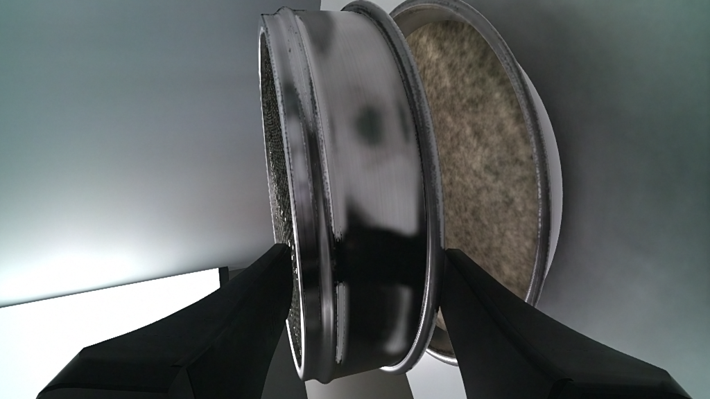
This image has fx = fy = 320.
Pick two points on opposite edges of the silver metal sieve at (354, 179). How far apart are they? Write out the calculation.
Actual span ≈ 14.7 cm
Edge pixels: (336, 11), (376, 369)
Span in pixels = √((376 − 336)² + (369 − 11)²) = 360 px
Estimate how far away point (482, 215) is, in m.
0.157
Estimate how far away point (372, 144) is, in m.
0.103
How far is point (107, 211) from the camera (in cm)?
133.5
